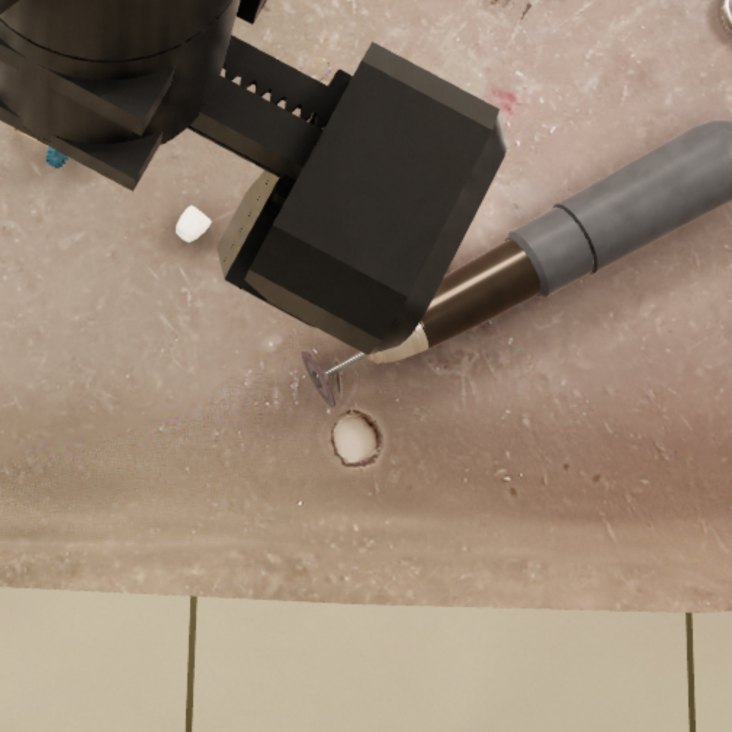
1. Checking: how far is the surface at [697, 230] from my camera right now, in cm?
61.4
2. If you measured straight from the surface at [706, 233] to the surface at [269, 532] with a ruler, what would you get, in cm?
18.7
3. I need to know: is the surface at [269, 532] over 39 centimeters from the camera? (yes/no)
Yes
